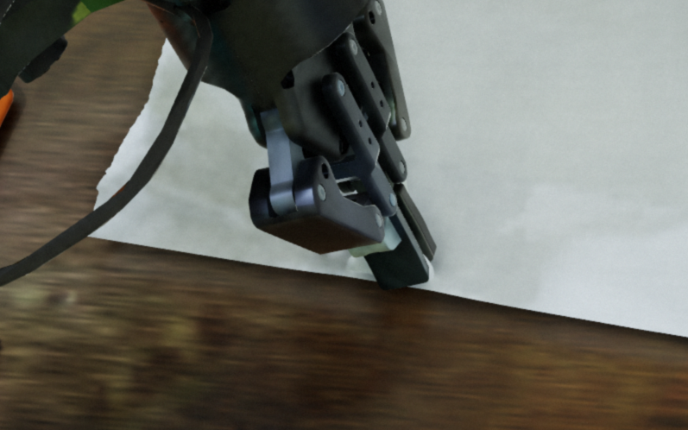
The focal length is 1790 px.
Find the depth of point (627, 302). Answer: approx. 72.2 centimetres
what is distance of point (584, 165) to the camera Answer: approx. 76.2 centimetres
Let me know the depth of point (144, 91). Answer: approx. 79.3 centimetres
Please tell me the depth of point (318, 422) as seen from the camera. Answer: approx. 71.8 centimetres
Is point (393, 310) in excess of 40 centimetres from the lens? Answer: yes
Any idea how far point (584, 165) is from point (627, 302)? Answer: approx. 7.0 centimetres
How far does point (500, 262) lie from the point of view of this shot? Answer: approx. 73.3 centimetres
